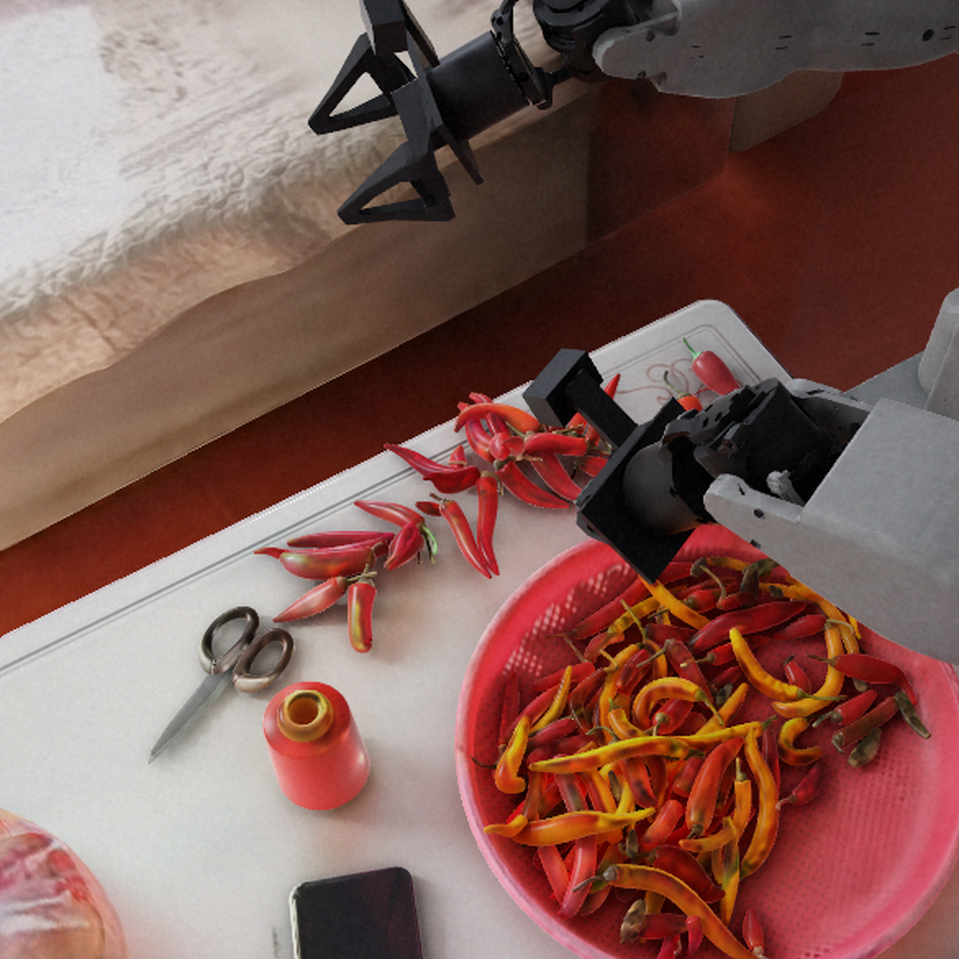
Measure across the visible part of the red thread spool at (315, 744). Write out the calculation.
Physical span ~ 5.8 cm
Opposite edges: (272, 759), (358, 730)
Span in pixels = sqrt((358 - 272)**2 + (759 - 730)**2) = 91 px
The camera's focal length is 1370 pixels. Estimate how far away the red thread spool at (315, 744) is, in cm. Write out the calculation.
Depth = focal length * physical span / span in pixels = 1370 * 5.8 / 91 = 87.3 cm
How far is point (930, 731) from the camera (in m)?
0.99
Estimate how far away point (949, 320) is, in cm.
139.2
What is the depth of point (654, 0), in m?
1.00
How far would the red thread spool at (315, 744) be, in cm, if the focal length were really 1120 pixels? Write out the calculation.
Depth = focal length * physical span / span in pixels = 1120 * 5.8 / 91 = 71.4 cm
